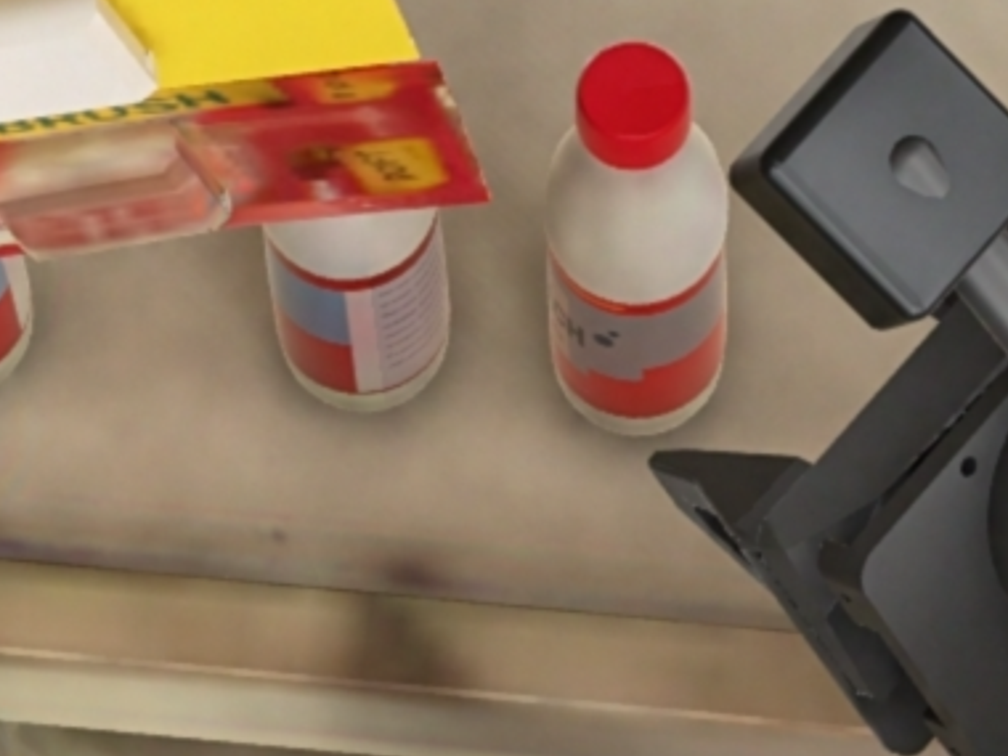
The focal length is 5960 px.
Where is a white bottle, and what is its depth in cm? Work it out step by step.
Pixel: (616, 324)
Endpoints: (547, 278), (726, 278)
Span in the image = 726 - 547 = 179 px
Real span ≈ 4.0 cm
Depth = focal length * real span / span in the image = 5960 * 4.0 / 179 = 133.2 cm
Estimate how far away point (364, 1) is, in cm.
89.9
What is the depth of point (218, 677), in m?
1.344
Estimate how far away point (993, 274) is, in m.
1.060
